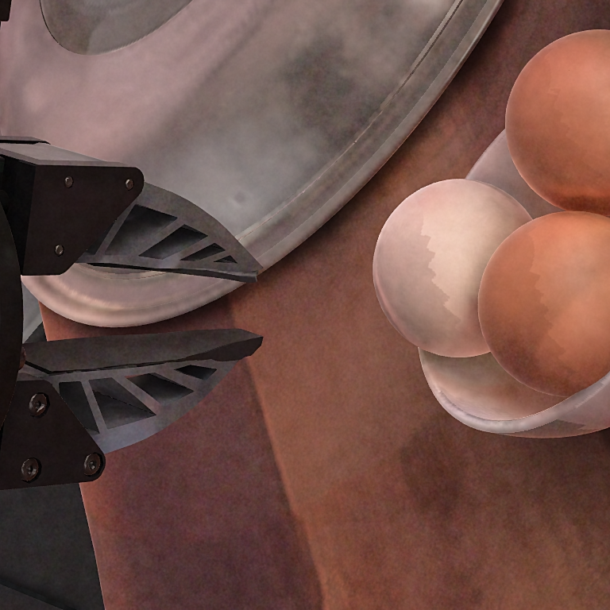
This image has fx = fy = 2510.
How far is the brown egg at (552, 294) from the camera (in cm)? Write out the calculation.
Real size ≈ 4.5 cm
Endpoints: (552, 213), (552, 395)
Size in the image = 395 − 213 = 182 px
Depth = focal length × real size / size in the image = 2510 × 4.5 / 182 = 62.1 cm
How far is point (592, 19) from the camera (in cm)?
75.4
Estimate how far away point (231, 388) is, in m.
0.831
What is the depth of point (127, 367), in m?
0.580
